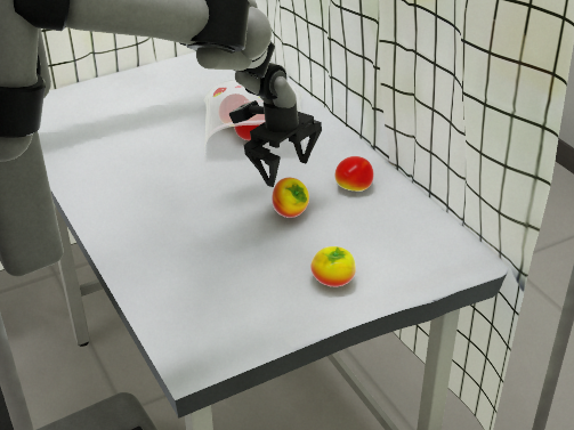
* **the tomato at (x=323, y=265) depth (m):** 1.45
* **pixel (x=11, y=324) depth (from camera) (m):** 2.46
* **depth offset pixel (x=153, y=78) relative to pixel (x=271, y=329) (m):** 0.66
* **pixel (x=217, y=370) depth value (m):** 1.33
* **greater camera distance (pixel (x=572, y=240), pixel (x=234, y=43)):** pixel (x=572, y=240)
